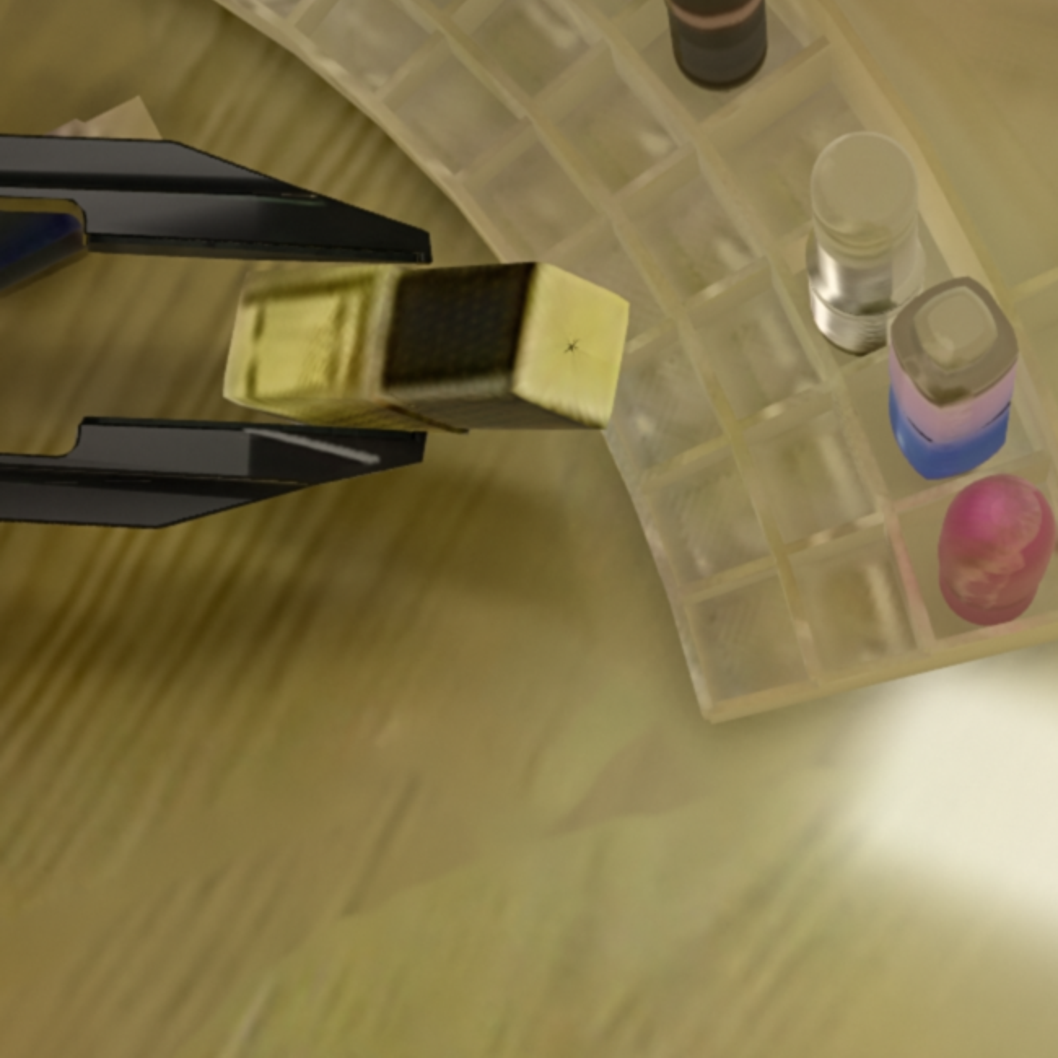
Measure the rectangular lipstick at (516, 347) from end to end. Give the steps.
Actual size ≈ 3.4 cm
Endpoints: (402, 326), (619, 366)
Apparent size = √((619 − 402)² + (366 − 326)²) = 221 px
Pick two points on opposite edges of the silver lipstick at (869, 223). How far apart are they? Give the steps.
Actual size ≈ 1.7 cm
Endpoints: (813, 223), (917, 223)
Apparent size = 917 − 813 = 104 px
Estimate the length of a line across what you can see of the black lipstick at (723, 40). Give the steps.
Actual size ≈ 1.7 cm
Endpoints: (672, 47), (766, 35)
Apparent size = √((766 − 672)² + (47 − 35)²) = 95 px
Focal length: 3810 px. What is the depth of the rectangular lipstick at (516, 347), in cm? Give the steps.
Depth = focal length × actual size ÷ apparent size = 3810 × 3.4 ÷ 221 = 58.6 cm
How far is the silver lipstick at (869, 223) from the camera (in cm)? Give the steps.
Depth = focal length × actual size ÷ apparent size = 3810 × 1.7 ÷ 104 = 62.3 cm
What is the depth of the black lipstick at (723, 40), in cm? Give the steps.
Depth = focal length × actual size ÷ apparent size = 3810 × 1.7 ÷ 95 = 68.2 cm
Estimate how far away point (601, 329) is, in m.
0.556
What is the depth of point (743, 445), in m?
0.675
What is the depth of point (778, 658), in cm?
68.5
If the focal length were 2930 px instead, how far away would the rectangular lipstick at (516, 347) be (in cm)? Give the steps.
Depth = focal length × actual size ÷ apparent size = 2930 × 3.4 ÷ 221 = 45.1 cm
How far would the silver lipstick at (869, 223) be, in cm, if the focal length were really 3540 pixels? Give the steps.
Depth = focal length × actual size ÷ apparent size = 3540 × 1.7 ÷ 104 = 57.9 cm
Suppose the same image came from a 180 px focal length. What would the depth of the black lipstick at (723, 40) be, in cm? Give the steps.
Depth = focal length × actual size ÷ apparent size = 180 × 1.7 ÷ 95 = 3.2 cm
